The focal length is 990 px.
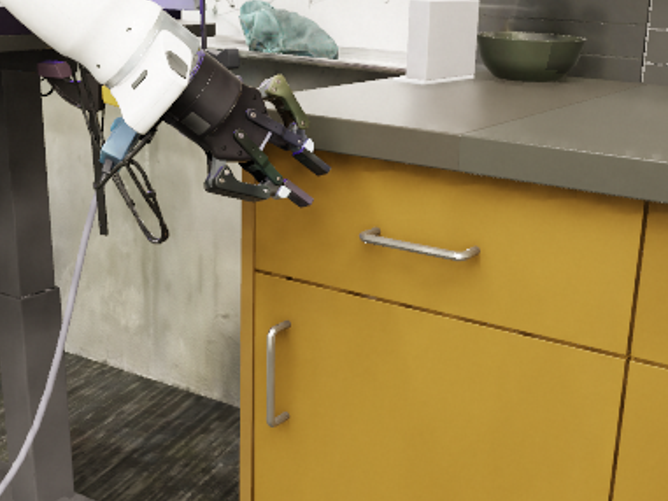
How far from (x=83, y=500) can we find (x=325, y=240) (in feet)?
2.65

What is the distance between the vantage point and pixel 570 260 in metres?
0.96

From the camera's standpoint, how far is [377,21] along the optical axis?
1859 mm

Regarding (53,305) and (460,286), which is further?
(53,305)

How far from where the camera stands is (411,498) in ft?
3.72

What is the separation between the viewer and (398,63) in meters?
1.85

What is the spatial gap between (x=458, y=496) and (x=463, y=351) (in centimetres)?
17.4

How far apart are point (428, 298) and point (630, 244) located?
9.14 inches

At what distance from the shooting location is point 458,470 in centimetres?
108.8

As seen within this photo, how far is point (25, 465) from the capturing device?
1.61 meters

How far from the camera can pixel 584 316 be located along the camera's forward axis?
0.96 m

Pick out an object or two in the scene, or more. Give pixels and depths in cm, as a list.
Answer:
- dark green bowl (498, 49): 140.7 cm
- napkin box (437, 44): 135.6 cm
- teal cloth (270, 27): 191.1 cm

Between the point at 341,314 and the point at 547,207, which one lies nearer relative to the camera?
the point at 547,207

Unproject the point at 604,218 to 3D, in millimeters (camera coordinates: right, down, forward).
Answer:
(257, -31, 931)

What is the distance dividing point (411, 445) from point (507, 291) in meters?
0.23

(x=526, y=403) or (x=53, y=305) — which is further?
(x=53, y=305)

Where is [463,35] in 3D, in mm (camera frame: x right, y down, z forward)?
(185, -305, 1405)

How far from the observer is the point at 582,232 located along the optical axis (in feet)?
3.10
